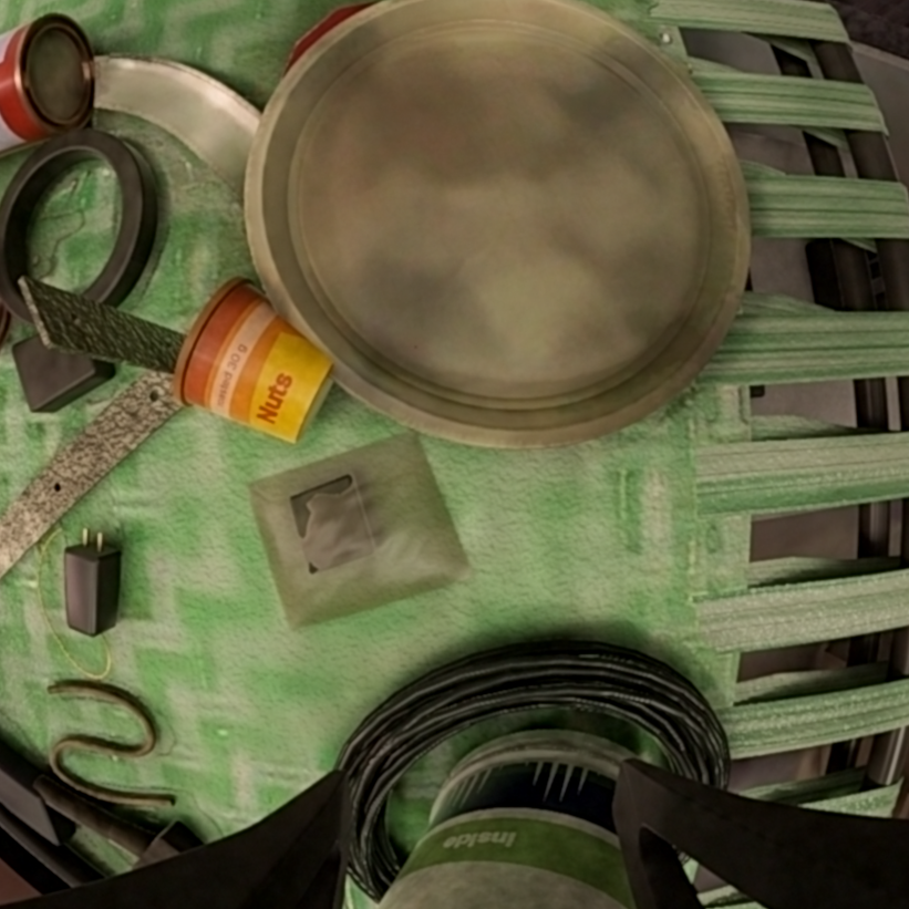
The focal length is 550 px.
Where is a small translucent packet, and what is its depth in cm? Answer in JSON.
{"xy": [330, 565], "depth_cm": 22.3}
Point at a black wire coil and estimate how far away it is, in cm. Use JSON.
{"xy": [415, 708], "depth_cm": 20.8}
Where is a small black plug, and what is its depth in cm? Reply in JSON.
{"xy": [85, 602], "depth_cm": 21.7}
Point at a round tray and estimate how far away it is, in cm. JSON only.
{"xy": [594, 218], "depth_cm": 22.2}
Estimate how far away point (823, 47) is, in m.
0.214
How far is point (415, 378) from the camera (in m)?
0.217
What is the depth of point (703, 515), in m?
0.222
